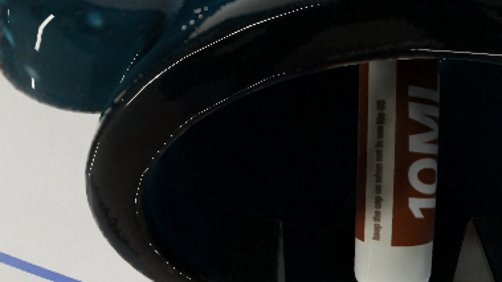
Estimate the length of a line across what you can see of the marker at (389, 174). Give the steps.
Physical size ~ 1.7 cm
Edge pixels: (356, 174), (436, 176)
Size in the image = sqrt((436 - 356)**2 + (176 - 174)**2) = 80 px
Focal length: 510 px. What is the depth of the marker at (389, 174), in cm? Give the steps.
Depth = focal length * physical size / size in the image = 510 * 1.7 / 80 = 10.8 cm
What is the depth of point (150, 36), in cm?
6.7
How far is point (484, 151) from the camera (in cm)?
13.1
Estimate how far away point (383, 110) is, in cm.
10.0
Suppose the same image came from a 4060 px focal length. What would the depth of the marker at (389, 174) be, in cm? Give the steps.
Depth = focal length * physical size / size in the image = 4060 * 1.7 / 80 = 86.3 cm
